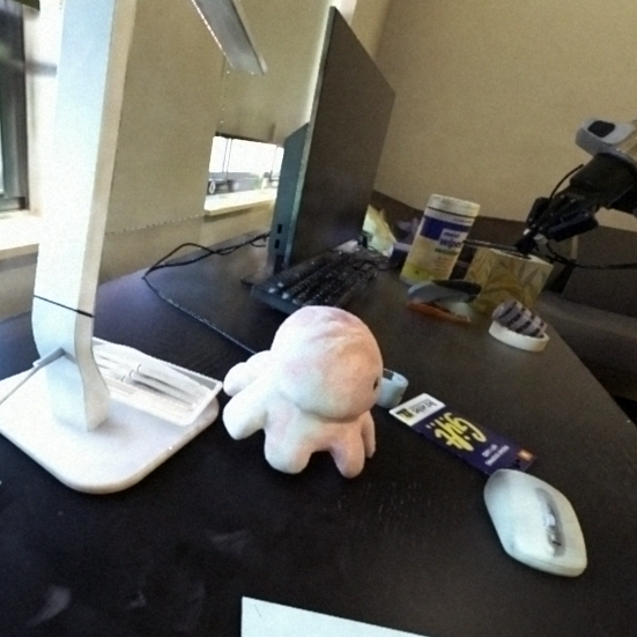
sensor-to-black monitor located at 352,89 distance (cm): 67.7
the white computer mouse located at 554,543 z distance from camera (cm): 36.1
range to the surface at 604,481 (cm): 51.5
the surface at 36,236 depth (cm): 60.9
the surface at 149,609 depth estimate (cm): 21.8
